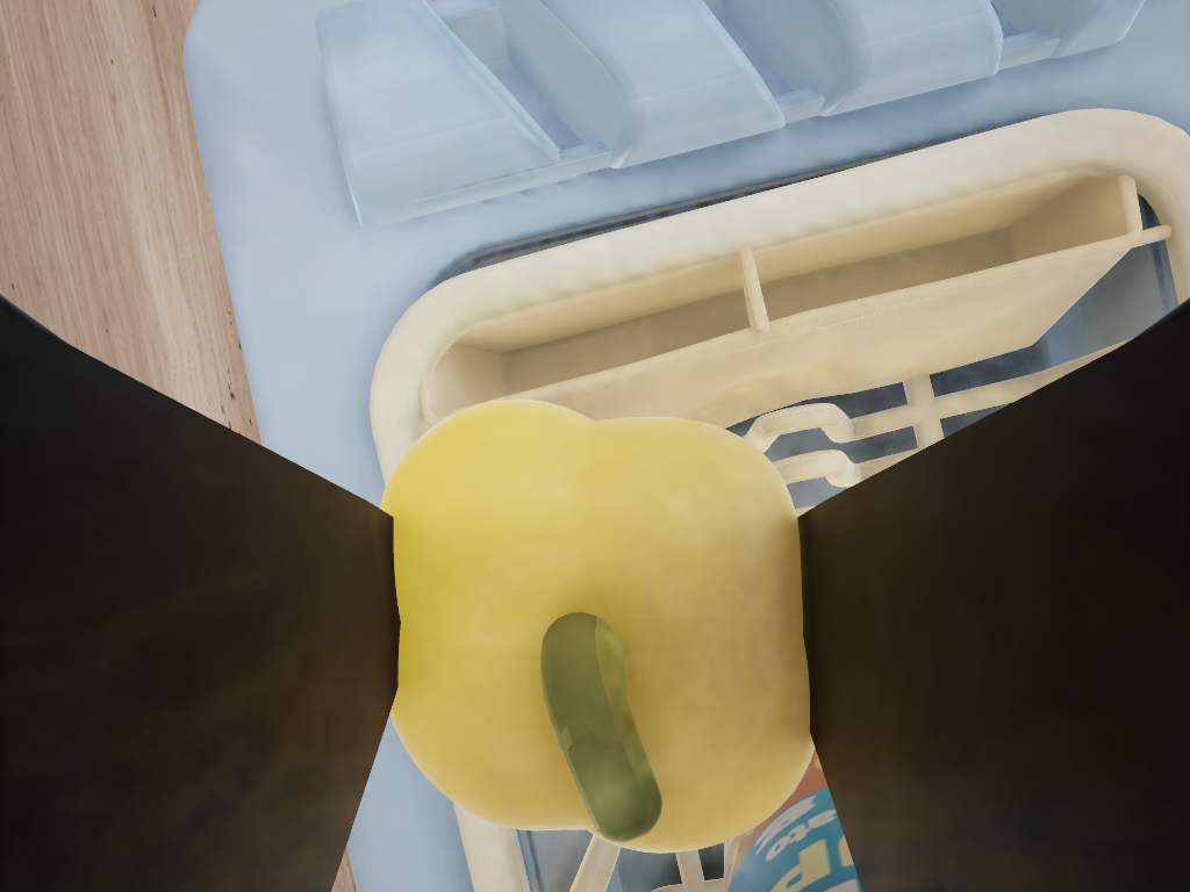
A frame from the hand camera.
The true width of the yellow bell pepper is 4.1 centimeters.
